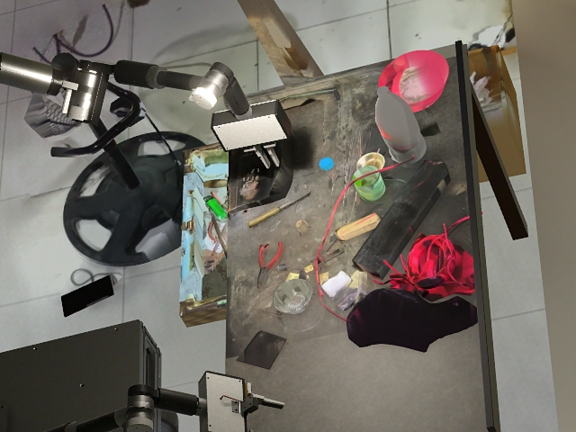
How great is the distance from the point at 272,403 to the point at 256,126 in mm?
639

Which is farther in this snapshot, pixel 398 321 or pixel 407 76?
pixel 407 76

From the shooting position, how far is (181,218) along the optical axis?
5645 millimetres

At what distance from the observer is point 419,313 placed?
4330 millimetres

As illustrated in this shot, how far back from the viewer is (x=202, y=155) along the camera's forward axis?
4903 millimetres

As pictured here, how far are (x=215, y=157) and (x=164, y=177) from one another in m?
0.83

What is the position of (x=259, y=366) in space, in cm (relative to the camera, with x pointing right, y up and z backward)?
(-5.9, -31.4, -440.3)

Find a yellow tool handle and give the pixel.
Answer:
(256, 221)

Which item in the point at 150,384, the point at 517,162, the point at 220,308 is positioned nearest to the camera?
the point at 220,308

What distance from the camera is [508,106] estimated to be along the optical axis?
210.06 inches

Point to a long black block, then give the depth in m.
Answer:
(367, 257), 4.464 m

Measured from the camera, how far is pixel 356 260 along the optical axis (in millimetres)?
4469

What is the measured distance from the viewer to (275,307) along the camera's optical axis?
4456mm

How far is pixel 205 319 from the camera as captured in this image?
4.63m

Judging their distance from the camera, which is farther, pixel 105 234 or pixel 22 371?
pixel 105 234

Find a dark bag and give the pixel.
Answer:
(388,315)

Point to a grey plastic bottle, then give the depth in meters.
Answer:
(400, 146), 4.567 meters

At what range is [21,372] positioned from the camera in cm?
500.3

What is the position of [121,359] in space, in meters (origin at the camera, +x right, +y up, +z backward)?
(-0.387, -0.334, -4.924)

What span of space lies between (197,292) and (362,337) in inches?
18.97

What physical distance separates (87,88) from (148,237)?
1.10m
